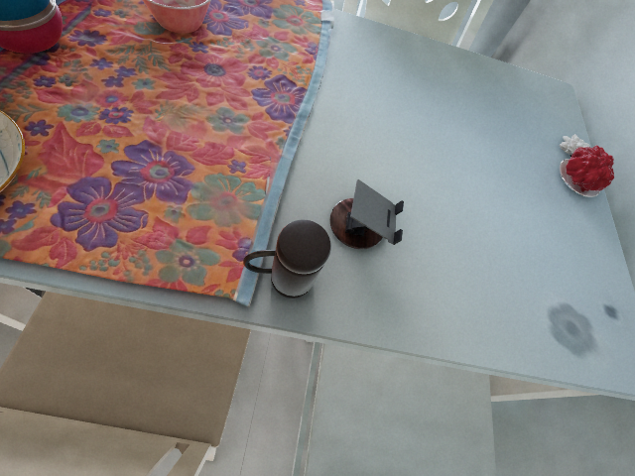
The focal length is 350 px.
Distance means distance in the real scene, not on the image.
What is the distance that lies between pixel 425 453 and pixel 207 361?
49.6 cm

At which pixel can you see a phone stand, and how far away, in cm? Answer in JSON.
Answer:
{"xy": [357, 228], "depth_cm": 56.7}

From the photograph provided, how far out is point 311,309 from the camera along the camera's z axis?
515 mm

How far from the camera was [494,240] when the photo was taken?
25.11 inches

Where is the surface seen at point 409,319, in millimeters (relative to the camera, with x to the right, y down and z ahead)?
(143, 127, 536)

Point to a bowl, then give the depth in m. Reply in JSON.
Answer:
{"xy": [13, 38], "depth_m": 0.567}

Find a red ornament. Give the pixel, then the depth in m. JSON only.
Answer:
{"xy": [585, 164], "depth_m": 0.699}

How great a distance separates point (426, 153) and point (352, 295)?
1.157 feet

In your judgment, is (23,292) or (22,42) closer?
(22,42)

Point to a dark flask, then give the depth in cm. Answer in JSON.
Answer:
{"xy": [291, 290], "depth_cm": 47.8}

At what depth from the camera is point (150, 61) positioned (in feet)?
2.158

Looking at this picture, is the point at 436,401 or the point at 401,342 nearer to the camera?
the point at 401,342

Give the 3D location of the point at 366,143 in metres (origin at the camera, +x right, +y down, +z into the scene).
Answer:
(0.098, -0.186, 0.685)

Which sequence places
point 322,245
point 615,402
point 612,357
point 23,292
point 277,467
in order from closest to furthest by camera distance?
point 322,245
point 612,357
point 615,402
point 23,292
point 277,467

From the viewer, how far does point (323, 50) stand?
30.75 inches

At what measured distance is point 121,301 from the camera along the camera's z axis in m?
0.486

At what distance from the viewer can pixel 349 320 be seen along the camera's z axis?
518 millimetres

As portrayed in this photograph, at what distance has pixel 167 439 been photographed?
0.628 m

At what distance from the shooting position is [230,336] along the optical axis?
76.7 centimetres

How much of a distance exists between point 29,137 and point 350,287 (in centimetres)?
53.1

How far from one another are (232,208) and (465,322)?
0.413 metres
